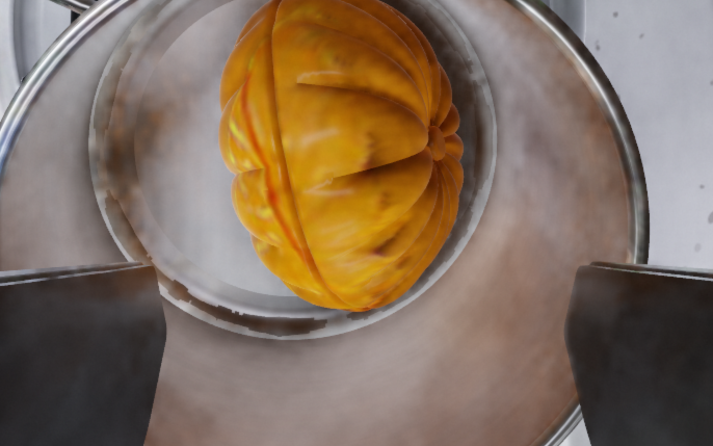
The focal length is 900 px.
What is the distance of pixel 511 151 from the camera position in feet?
0.576

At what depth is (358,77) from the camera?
5.35 inches

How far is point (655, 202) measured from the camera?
219mm

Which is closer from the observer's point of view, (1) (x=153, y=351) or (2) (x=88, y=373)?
(2) (x=88, y=373)

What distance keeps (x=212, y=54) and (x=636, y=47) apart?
9.7cm

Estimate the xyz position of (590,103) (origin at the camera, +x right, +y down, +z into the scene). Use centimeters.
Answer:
(3.2, -1.6, 12.4)

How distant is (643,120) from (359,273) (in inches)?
3.98

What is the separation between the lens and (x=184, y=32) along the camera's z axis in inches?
6.82

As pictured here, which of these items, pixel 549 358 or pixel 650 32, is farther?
pixel 650 32

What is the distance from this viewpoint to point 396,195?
0.453ft

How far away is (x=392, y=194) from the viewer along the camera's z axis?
5.42 inches

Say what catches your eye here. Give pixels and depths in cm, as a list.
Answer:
- orange toy pumpkin [349,105]: 13.4 cm

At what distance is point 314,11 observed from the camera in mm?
140

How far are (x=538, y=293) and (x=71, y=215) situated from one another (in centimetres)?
8.4

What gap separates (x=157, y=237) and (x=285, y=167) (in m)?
0.060

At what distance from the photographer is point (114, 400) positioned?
0.086 metres

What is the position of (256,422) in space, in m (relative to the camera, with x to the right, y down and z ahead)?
(-0.018, 0.036, 0.165)
